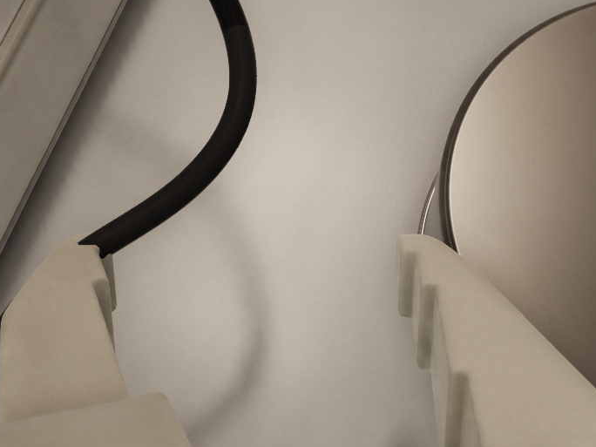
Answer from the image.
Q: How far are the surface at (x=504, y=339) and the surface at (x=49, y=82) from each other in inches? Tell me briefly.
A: The distance is about 4.2 inches.
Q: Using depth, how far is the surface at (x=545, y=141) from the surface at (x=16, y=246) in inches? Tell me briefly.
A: Somewhere around 3.8 inches.
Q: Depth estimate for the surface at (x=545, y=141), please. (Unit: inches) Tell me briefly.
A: 7.7 inches from the camera.
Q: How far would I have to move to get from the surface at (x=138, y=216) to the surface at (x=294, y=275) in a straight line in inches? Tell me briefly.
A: I get 2.4 inches.
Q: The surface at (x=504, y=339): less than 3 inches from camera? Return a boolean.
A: false
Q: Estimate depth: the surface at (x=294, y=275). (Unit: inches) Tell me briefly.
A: Roughly 8.8 inches from the viewpoint.
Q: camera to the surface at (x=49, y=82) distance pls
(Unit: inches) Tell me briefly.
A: 8.6 inches.
